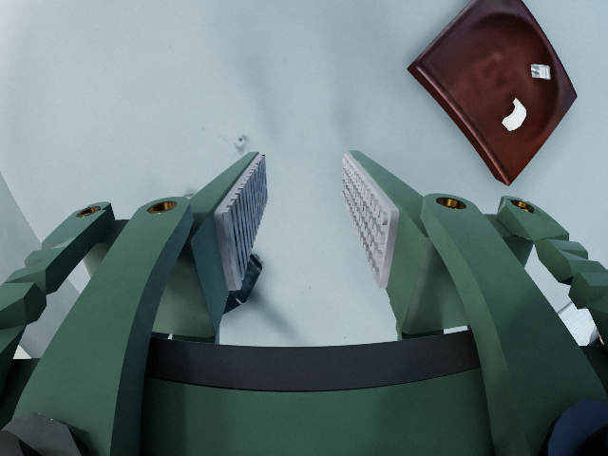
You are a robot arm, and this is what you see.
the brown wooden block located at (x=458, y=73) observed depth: 0.117m.
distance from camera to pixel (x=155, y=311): 0.026m.
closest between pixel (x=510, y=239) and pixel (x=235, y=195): Pixel (x=510, y=239).
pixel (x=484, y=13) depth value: 0.097m.
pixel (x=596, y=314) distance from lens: 0.018m.
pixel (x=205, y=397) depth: 0.019m.
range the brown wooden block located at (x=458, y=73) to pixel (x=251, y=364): 0.164m.
